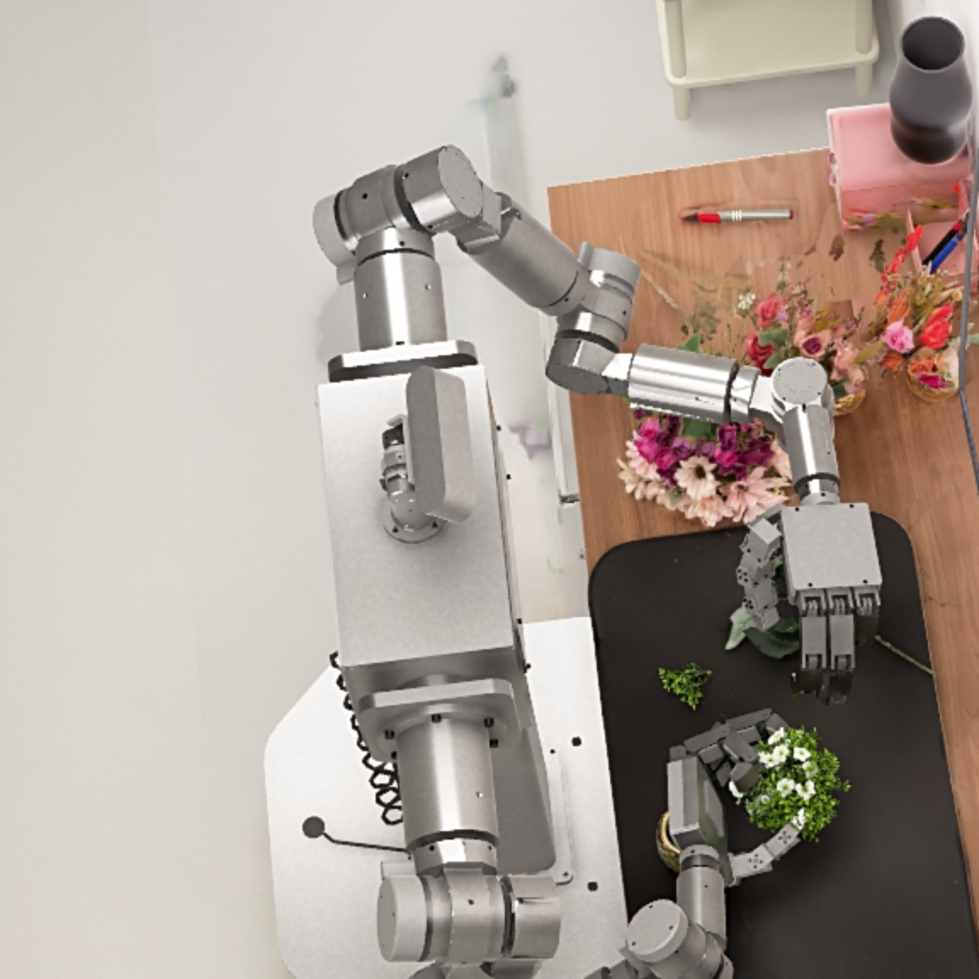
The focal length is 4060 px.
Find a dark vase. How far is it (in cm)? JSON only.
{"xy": [920, 121], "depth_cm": 464.5}
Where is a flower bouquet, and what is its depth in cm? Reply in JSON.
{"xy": [843, 369], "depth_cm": 458.9}
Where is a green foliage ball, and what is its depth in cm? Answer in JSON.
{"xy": [763, 801], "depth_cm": 438.8}
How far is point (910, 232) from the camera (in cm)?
480.6
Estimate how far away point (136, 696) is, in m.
5.45
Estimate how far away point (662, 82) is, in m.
5.80
